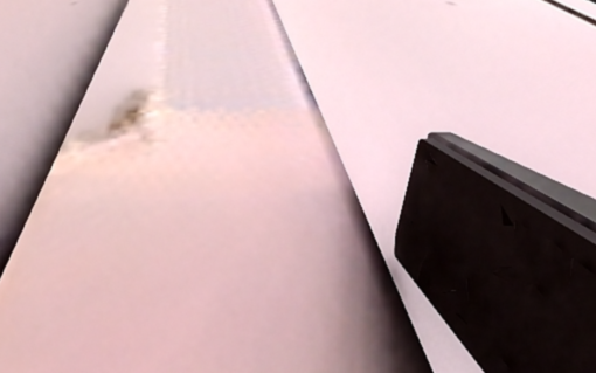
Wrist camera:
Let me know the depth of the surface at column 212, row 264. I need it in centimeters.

6.4 centimeters.

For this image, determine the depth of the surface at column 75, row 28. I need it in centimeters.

17.9 centimeters.

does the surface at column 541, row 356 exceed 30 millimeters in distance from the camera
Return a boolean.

True

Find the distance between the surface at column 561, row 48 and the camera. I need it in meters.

0.209 meters.

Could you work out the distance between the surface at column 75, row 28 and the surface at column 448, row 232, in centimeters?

18.3 centimeters.

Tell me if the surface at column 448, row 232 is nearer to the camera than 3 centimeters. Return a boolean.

False

